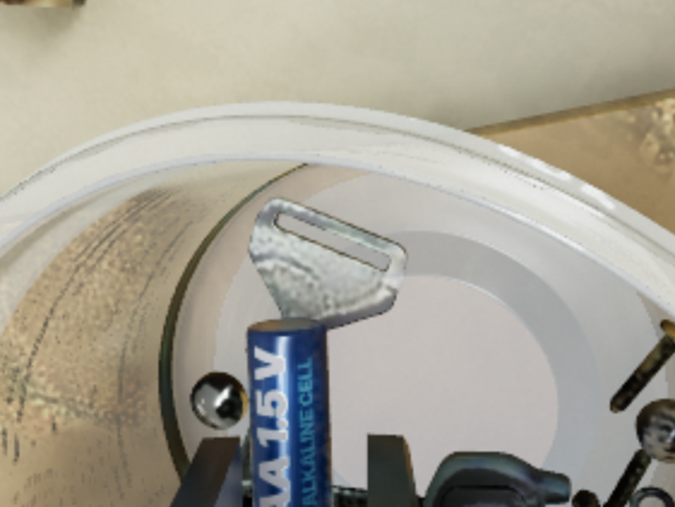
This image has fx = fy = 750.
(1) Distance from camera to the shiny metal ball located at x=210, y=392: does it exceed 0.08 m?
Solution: yes
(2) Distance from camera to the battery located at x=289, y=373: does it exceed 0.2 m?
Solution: no
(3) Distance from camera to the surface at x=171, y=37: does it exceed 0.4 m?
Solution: no
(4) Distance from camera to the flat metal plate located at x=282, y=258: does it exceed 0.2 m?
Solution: no
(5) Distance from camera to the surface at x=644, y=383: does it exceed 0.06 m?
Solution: yes
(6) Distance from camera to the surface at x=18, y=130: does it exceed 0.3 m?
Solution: no
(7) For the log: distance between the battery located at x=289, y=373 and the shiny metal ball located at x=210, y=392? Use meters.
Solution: 0.028 m
